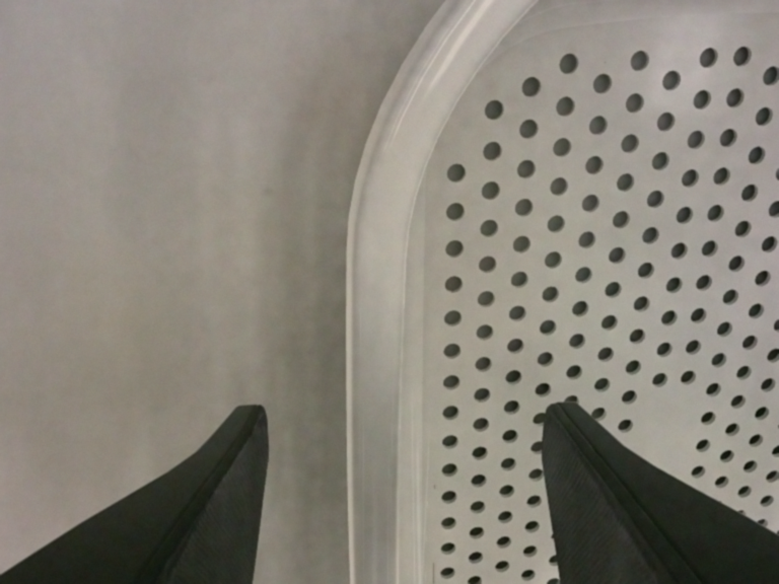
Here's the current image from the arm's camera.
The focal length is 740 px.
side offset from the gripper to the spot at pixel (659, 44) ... 0.074m right
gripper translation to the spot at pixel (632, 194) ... 0.072m right; 0.048m up; 0.094m forward
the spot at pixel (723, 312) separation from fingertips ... 0.156m
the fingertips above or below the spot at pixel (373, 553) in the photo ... Above
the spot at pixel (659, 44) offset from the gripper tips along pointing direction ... 0.085m
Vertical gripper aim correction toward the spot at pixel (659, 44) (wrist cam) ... Up
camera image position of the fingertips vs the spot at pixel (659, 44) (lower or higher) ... Lower
